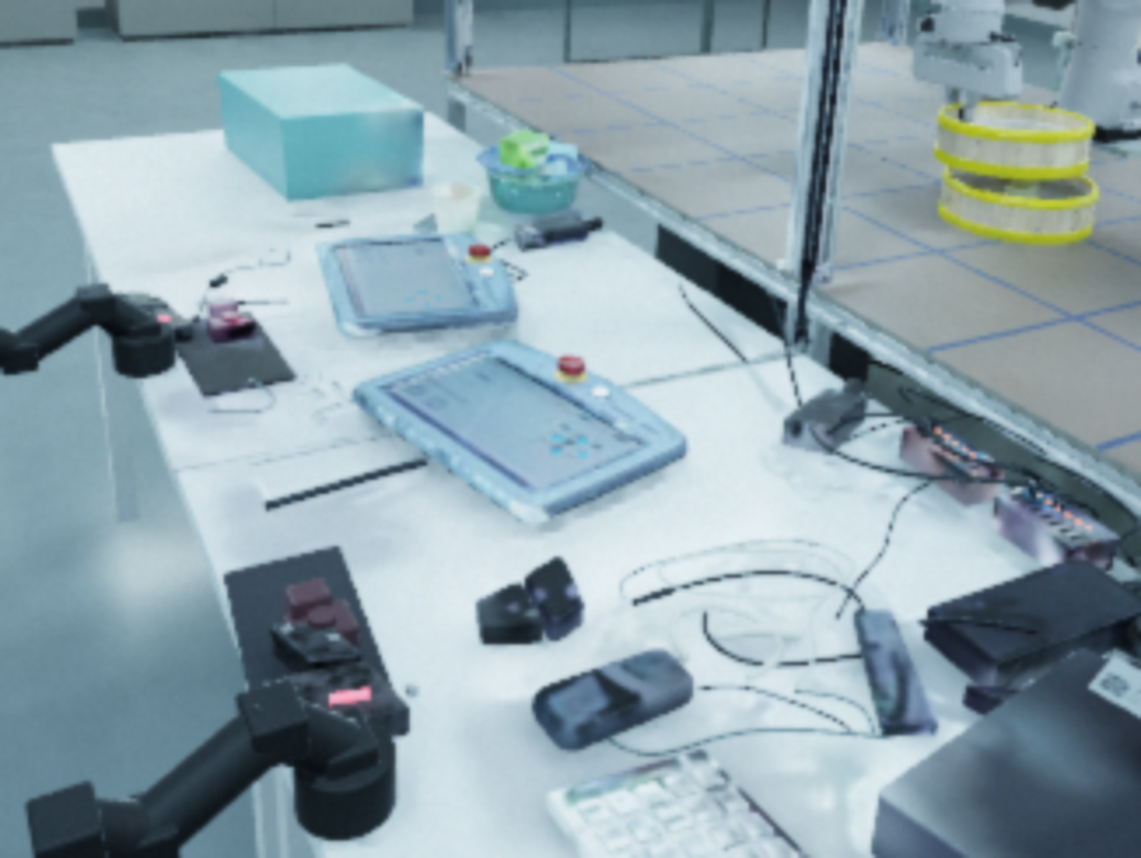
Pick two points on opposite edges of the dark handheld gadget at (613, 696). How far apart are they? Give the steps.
Actual size: about 12.3 cm
Edges: (539, 727), (685, 668)
Apparent size = sqrt((685 - 539)^2 + (727 - 668)^2) = 157 px
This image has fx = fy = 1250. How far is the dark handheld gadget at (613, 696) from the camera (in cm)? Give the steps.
Depth = focal length * actual size / apparent size = 1250 * 12.3 / 157 = 97.9 cm
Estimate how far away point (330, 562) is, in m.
1.10
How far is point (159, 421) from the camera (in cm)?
132.8
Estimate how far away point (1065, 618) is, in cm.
103.5
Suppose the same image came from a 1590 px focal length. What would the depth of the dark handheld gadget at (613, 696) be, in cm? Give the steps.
Depth = focal length * actual size / apparent size = 1590 * 12.3 / 157 = 124.6 cm
